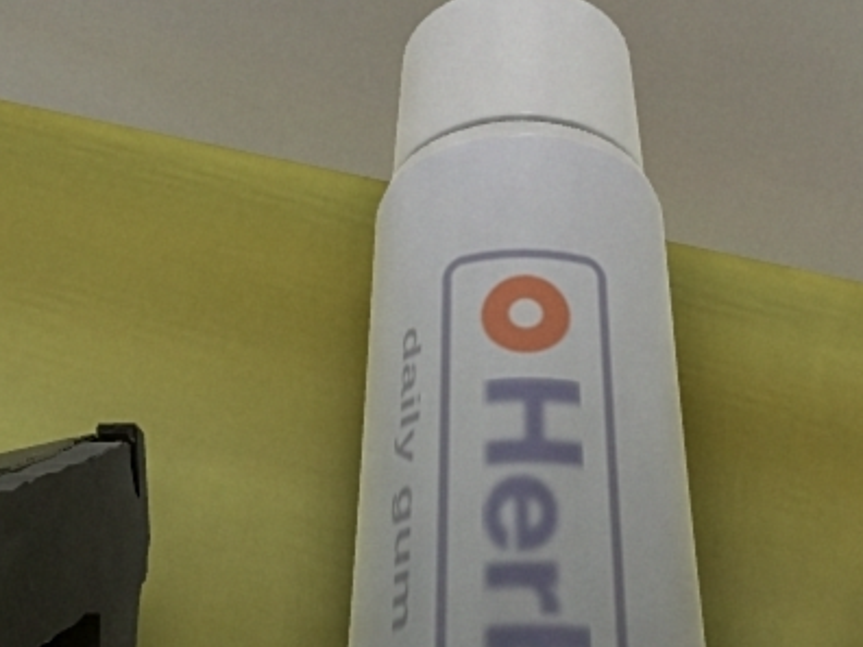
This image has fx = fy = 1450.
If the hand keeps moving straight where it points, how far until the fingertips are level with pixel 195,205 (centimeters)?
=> 6.7
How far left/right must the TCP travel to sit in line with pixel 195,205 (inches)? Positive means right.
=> -1.5
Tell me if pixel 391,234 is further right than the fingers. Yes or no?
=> no
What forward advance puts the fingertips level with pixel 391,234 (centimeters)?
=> 3.8
